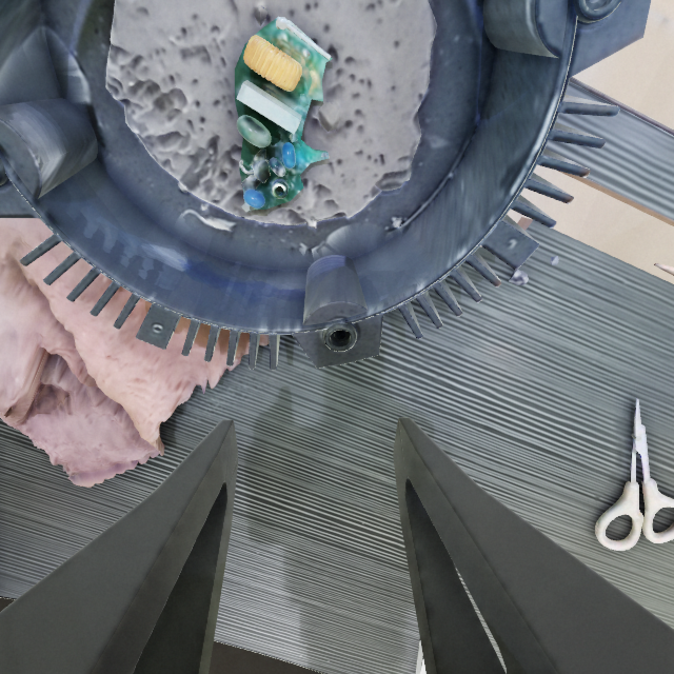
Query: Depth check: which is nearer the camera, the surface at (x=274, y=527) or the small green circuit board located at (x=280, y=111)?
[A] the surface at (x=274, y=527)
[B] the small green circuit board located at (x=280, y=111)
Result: [B]
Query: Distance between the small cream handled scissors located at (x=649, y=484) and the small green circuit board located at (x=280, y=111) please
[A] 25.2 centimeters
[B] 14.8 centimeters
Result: [A]
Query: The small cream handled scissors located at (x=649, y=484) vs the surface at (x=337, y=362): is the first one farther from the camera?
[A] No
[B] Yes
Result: [B]
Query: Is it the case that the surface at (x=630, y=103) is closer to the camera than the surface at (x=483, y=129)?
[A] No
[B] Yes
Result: [A]
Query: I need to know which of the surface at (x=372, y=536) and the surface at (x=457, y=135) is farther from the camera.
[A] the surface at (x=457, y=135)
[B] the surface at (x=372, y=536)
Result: [B]
